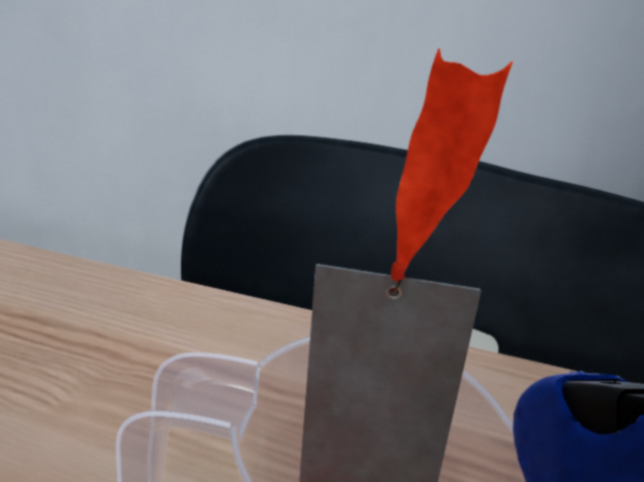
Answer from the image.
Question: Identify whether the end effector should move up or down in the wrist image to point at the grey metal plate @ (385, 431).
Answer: Down

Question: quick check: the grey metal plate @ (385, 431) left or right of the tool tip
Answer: Right

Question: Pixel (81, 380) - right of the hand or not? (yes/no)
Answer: No

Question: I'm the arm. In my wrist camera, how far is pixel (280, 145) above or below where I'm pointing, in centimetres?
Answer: 6.3 centimetres up

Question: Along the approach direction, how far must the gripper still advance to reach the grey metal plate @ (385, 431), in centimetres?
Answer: Roughly 8.4 centimetres

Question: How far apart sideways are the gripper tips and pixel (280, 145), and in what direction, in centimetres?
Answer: 2.4 centimetres right

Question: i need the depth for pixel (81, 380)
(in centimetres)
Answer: Roughly 32.3 centimetres

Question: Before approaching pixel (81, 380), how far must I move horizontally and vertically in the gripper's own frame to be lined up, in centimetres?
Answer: 9.5 centimetres left, 7.8 centimetres down

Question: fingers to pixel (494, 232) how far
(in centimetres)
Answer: Roughly 41.3 centimetres

